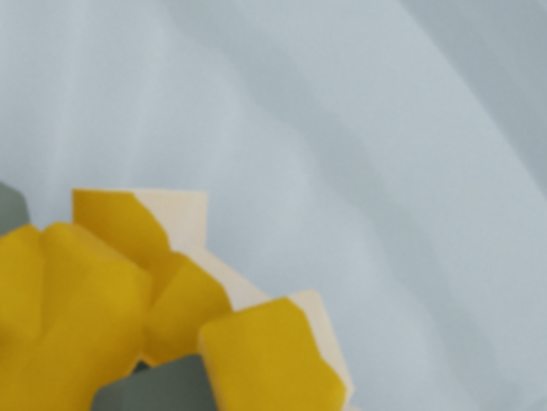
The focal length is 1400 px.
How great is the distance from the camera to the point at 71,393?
84 millimetres

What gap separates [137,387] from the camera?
0.081 m

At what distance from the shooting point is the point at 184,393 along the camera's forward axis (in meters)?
0.082

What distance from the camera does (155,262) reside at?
88 millimetres
